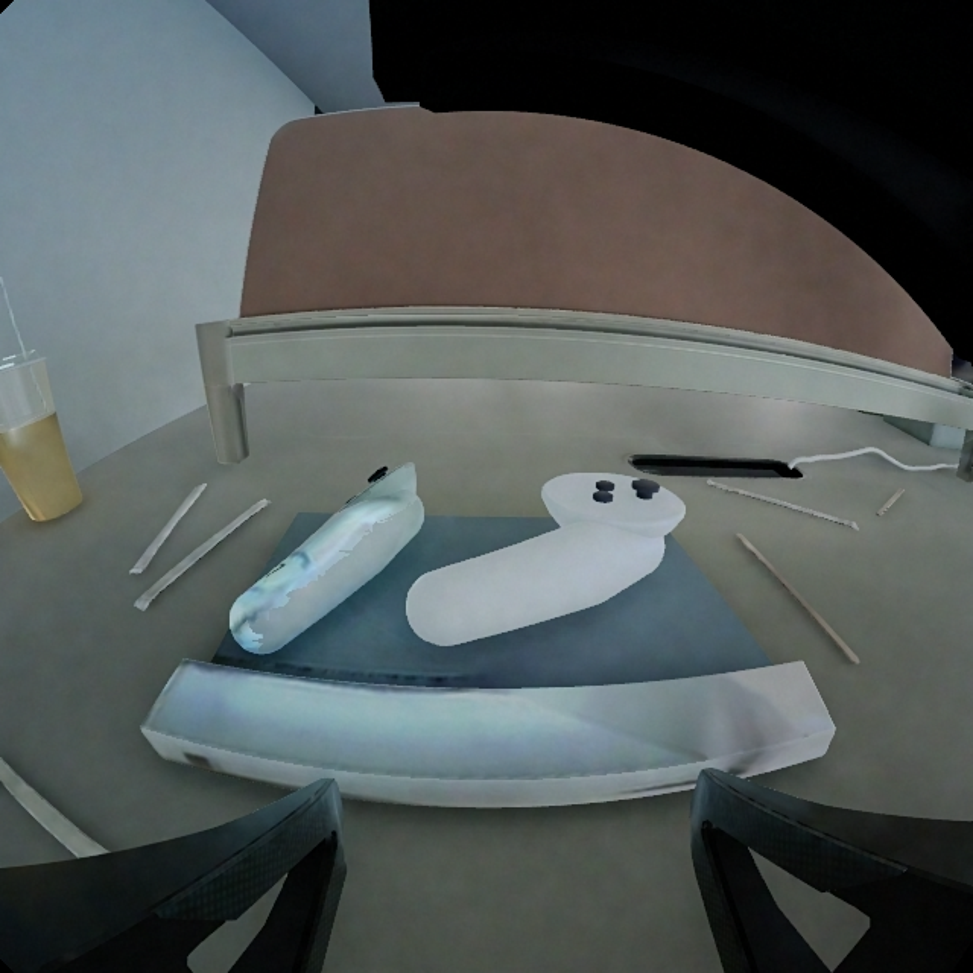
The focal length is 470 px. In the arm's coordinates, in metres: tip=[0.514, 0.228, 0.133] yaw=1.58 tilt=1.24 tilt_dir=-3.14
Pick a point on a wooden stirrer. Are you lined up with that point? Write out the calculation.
Wooden stirrer: at (849, 651)
Where the gripper would land if lowered straight down: (505, 886)
Error right in the picture ≈ 0.180 m
Error up in the picture ≈ 0.084 m
Picture right, in the arm's axes = (cos(yaw), sin(yaw)) = (cos(1.58), sin(1.58)) = (-0.009, 1.000)
Picture up, in the arm's axes = (-sin(yaw), cos(yaw)) = (-1.000, -0.009)
Move = error right * picture right + error up * picture up = 0.180 * (-0.009, 1.000) + 0.084 * (-1.000, -0.009) = (-0.086, 0.179) m
Goal = tip + move = (0.514, 0.228) + (-0.086, 0.179) = (0.428, 0.407) m
Length of the move = sqrt((-0.086)^2 + 0.179^2) = 0.199 m
Lined up (within 0.02 m)? 0.199 >= 0.02, so no
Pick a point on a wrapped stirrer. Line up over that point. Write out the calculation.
Wrapped stirrer: at (164, 581)
Where the gripper would land if lowered straight down: (505, 886)
Error right in the picture ≈ -0.194 m
Error up in the picture ≈ 0.139 m
Picture right, in the arm's axes = (cos(yaw), sin(yaw)) = (cos(1.58), sin(1.58)) = (-0.009, 1.000)
Picture up, in the arm's axes = (-sin(yaw), cos(yaw)) = (-1.000, -0.009)
Move = error right * picture right + error up * picture up = -0.194 * (-0.009, 1.000) + 0.139 * (-1.000, -0.009) = (-0.137, -0.195) m
Goal = tip + move = (0.514, 0.228) + (-0.137, -0.195) = (0.377, 0.033) m
Length of the move = sqrt((-0.137)^2 + (-0.195)^2) = 0.238 m
Lined up before the move (within 0.02 m)? 0.238 >= 0.02, so no
